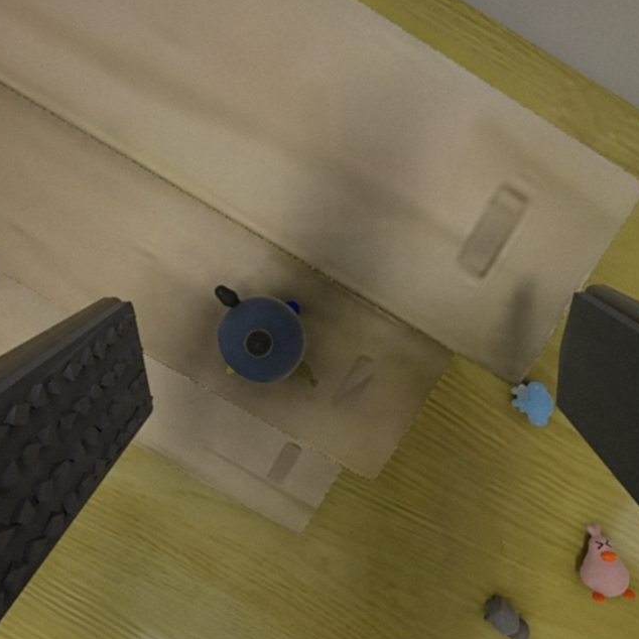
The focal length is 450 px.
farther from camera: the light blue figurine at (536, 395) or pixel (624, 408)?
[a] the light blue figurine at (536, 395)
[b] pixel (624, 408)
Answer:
a
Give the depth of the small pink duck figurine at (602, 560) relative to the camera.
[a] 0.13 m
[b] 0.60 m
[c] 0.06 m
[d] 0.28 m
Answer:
d
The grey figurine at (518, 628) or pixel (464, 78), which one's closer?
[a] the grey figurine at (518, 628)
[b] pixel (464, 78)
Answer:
b
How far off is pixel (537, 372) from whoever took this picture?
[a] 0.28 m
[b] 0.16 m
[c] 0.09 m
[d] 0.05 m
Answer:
a
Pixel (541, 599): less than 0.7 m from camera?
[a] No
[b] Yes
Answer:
b
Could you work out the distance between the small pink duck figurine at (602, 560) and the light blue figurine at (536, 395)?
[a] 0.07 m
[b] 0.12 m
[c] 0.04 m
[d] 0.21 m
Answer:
b
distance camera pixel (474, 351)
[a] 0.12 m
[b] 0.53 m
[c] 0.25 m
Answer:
a
